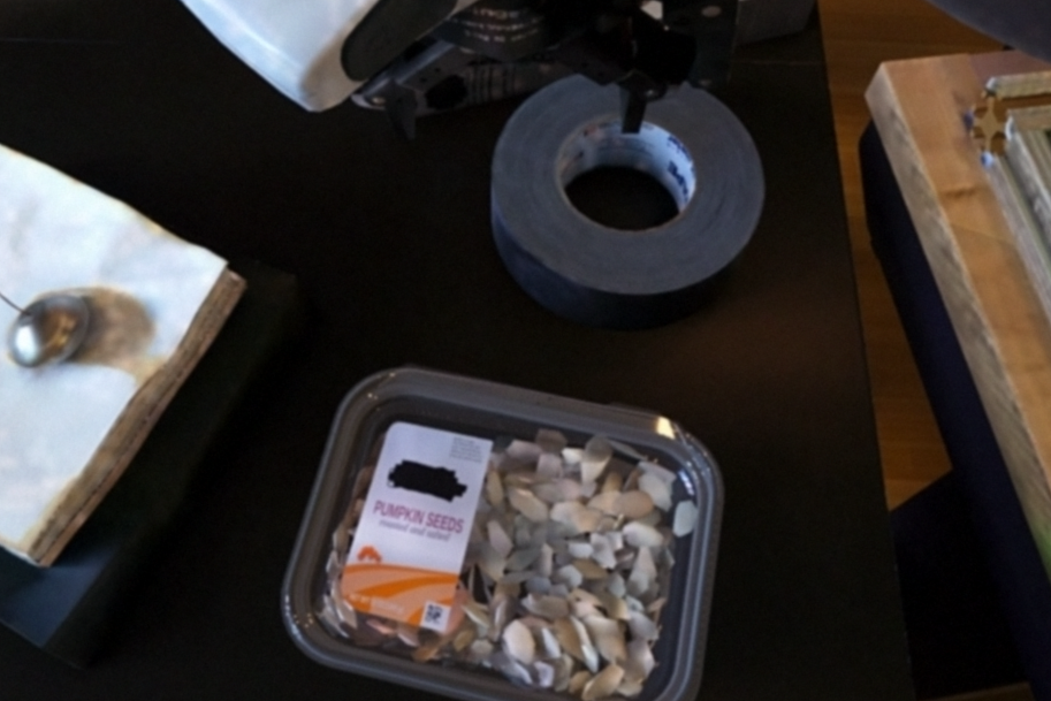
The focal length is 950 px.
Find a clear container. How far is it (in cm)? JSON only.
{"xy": [428, 518], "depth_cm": 43.6}
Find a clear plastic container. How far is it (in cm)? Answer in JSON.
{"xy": [519, 394], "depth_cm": 46.3}
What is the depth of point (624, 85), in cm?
33.8
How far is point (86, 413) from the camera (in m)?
0.443
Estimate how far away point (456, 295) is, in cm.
56.3
